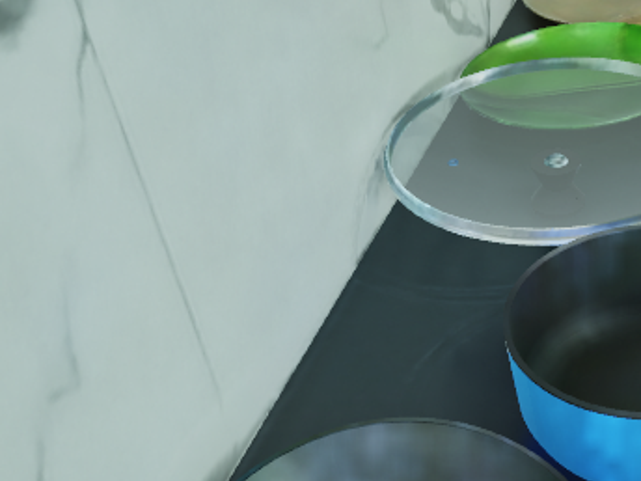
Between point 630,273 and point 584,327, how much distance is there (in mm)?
41

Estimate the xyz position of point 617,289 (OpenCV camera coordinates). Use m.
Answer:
(0.169, 0.028, 0.589)

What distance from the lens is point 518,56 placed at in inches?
35.49

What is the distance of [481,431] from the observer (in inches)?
19.62

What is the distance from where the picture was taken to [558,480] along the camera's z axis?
472mm

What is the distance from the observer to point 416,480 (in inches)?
20.26

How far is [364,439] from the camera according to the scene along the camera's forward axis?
0.513 m

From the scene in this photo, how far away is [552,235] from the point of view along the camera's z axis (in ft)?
1.969

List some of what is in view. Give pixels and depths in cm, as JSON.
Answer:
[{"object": "large glass lid", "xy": [520, 129], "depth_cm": 73.7}]

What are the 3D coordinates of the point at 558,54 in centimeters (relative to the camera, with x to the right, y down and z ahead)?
(20.3, -15.8, 89.9)

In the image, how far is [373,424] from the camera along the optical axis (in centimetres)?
51.0

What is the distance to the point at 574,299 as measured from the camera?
585 millimetres
